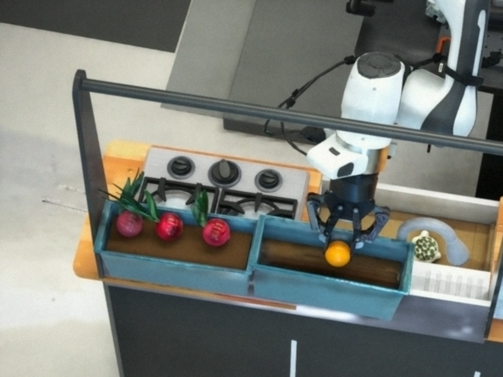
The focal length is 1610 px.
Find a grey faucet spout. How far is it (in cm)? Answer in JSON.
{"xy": [455, 251], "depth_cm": 267.4}
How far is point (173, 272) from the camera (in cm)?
268.8
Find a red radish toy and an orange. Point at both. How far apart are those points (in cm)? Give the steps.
Red radish toy: at (219, 229), depth ≈ 264.9 cm
Orange: at (340, 250), depth ≈ 263.3 cm
Difference across the image ≈ 20.1 cm
Depth difference = 264.9 − 263.3 = 1.6 cm
Distance = √(difference across the image² + depth difference²) = √(20.1² + 1.6²) = 20.2 cm
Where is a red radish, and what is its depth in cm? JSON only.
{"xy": [172, 228], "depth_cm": 265.5}
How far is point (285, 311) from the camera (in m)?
2.816
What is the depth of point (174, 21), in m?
3.835
